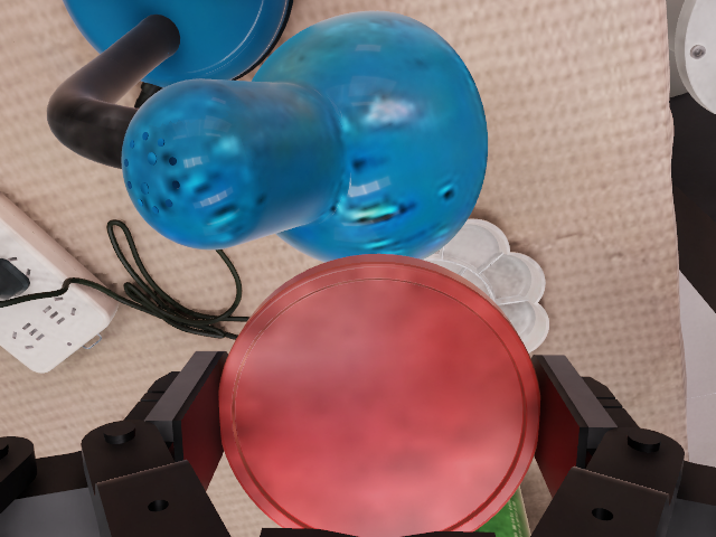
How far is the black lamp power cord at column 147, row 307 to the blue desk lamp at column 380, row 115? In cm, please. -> Approximately 33 cm.
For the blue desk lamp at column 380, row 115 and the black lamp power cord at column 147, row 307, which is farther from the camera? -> The black lamp power cord, I'd say.
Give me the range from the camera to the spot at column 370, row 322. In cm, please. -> I'd say 14 cm.
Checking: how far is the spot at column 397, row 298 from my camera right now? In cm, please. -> Around 13 cm.
